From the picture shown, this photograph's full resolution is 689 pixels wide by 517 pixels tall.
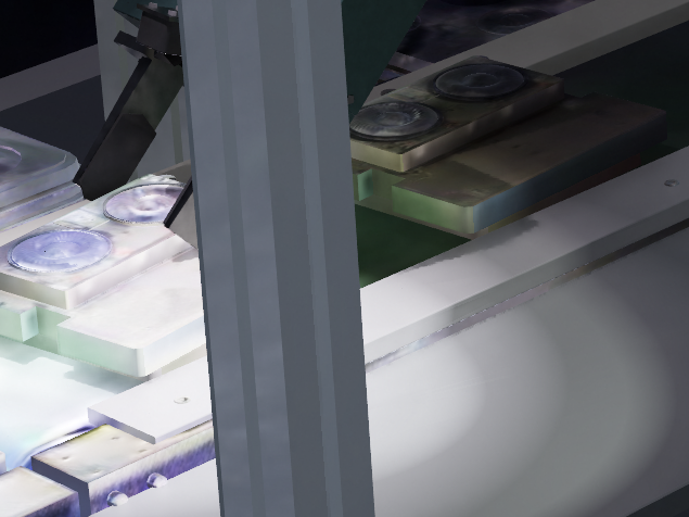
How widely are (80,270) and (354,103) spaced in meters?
0.150

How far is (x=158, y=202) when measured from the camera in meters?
1.795

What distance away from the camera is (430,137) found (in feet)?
6.106

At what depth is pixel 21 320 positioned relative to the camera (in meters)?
1.721

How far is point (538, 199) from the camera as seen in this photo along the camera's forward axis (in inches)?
72.39

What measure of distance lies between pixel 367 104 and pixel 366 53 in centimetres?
15.6

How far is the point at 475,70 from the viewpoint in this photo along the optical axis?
193.6cm

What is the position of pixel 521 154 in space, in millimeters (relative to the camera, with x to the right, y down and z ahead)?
(87, -51, 1859)

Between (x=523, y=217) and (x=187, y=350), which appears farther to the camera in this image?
(x=523, y=217)

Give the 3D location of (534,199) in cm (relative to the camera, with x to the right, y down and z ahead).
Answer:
(9.3, -2.9, 183.6)

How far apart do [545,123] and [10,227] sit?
0.915 feet

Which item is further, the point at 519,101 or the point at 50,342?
the point at 519,101

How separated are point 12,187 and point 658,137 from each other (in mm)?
331

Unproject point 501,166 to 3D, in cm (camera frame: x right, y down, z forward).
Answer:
(7.7, -4.5, 184.6)

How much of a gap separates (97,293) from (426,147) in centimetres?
21.0

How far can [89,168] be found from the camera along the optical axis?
5.946ft

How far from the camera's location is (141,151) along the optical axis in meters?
1.829

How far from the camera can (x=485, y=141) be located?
1.878 metres

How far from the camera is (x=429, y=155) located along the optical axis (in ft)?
6.100

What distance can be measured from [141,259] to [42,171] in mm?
206

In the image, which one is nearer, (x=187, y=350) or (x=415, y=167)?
(x=187, y=350)
